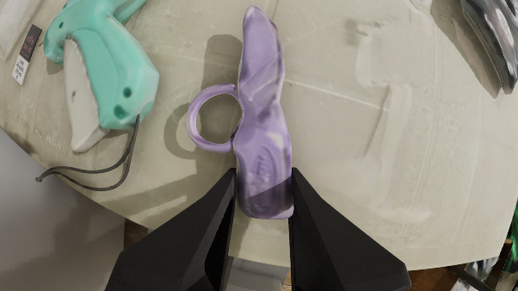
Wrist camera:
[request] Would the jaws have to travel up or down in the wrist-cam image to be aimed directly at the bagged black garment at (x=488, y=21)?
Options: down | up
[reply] up
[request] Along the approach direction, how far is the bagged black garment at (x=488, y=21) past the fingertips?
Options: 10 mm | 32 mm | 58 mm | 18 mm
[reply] 58 mm
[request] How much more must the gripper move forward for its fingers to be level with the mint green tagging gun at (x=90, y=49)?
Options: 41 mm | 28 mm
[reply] 28 mm
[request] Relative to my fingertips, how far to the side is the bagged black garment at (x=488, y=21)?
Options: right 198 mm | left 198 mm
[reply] right 198 mm
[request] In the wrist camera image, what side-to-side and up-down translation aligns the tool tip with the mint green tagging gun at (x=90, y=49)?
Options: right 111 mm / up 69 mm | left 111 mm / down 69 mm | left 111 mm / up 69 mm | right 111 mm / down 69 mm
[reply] left 111 mm / up 69 mm
